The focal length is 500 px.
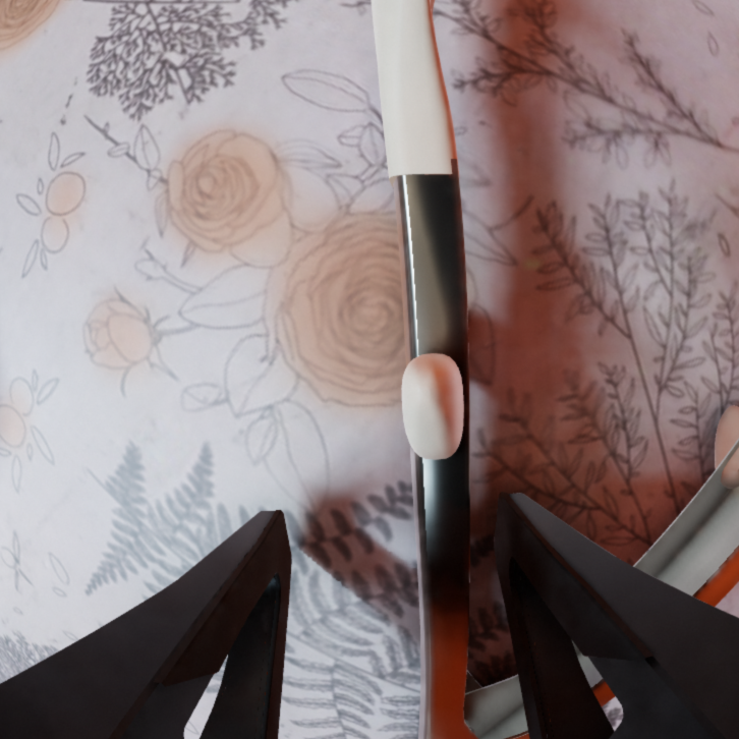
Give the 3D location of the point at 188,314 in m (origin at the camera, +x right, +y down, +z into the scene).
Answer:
(-0.039, -0.012, 0.102)

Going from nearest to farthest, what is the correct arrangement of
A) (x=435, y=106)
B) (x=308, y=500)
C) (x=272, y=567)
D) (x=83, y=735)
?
(x=83, y=735), (x=435, y=106), (x=272, y=567), (x=308, y=500)

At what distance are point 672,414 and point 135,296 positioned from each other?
0.123 meters

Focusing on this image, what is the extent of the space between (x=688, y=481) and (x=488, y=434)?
5.3 centimetres

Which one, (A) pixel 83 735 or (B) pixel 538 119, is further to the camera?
(B) pixel 538 119

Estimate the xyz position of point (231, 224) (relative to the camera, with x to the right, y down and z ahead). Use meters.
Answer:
(-0.029, -0.031, 0.099)

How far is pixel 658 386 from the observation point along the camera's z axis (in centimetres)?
9.7

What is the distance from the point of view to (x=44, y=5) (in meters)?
0.096

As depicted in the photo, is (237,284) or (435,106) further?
(237,284)

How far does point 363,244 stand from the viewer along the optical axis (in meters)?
0.098

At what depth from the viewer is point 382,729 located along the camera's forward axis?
11.1 cm

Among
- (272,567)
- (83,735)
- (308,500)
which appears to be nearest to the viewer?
(83,735)

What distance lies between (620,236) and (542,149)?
0.025 m

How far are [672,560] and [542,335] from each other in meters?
0.058

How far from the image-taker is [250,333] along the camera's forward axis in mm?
102

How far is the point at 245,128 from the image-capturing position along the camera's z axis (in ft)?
0.318

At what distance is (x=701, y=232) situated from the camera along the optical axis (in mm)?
93

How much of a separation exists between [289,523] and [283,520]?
0.037 feet

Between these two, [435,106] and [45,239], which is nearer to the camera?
[435,106]

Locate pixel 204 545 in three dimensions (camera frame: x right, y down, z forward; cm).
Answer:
(-3.9, 4.1, 10.8)

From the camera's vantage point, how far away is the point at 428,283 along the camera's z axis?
6.2 cm

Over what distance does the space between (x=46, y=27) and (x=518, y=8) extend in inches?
4.94

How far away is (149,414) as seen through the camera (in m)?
0.105
